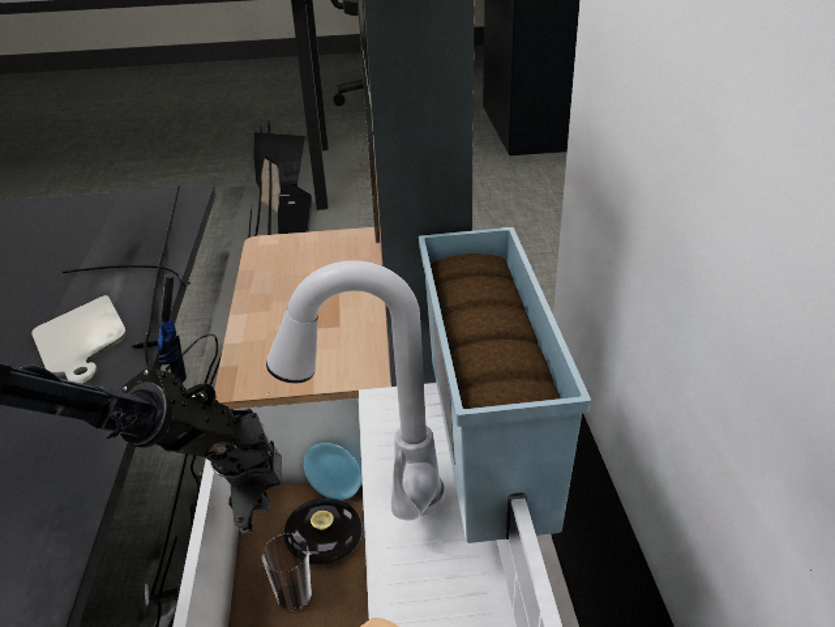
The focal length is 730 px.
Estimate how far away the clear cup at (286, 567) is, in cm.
74.9
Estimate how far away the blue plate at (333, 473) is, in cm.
86.0
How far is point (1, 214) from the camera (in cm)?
128.1
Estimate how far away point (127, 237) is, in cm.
119.5
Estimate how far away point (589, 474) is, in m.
1.051
